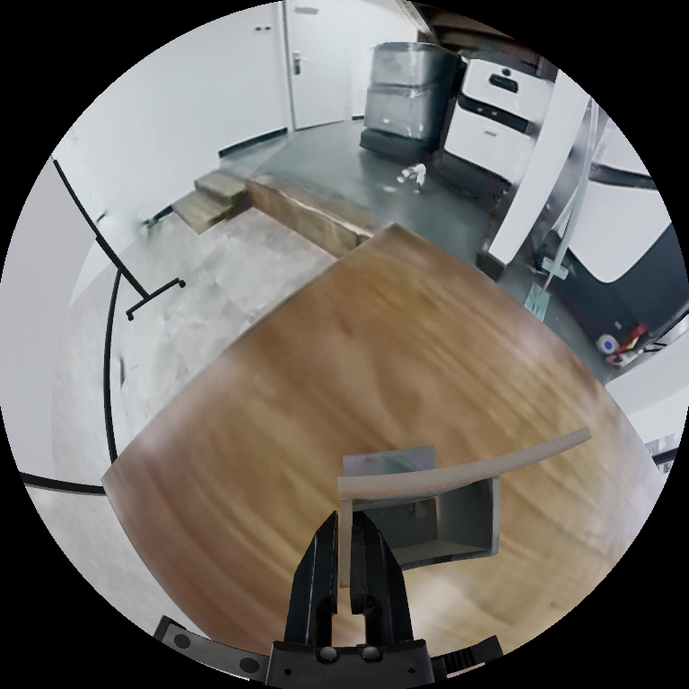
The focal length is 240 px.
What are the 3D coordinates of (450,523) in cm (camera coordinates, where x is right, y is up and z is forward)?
(7.8, -13.1, 13.0)

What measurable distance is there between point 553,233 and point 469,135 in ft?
2.447

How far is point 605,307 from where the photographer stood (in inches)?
24.01

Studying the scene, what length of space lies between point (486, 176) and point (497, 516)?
1.627 metres

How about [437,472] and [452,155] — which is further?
[452,155]

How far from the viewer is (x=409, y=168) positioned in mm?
1025

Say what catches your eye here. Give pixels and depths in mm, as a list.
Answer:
- teal flat mop (534, 299): 842 mm
- open grey box (477, 525): 94 mm

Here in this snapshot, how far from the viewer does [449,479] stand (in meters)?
0.043

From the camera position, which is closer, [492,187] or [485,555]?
[485,555]

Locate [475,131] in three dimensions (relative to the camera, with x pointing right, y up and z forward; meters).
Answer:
(0.749, 1.223, 0.849)

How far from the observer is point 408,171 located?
3.385 ft

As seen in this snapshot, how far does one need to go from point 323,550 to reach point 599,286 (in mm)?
1256

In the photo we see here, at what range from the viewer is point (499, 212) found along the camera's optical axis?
1.115m

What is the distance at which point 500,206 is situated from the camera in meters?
1.083

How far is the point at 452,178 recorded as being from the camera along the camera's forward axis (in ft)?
3.988

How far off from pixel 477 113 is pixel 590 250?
96.8 centimetres

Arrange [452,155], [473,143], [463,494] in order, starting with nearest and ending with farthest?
1. [463,494]
2. [473,143]
3. [452,155]

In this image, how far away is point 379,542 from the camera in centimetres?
7.0
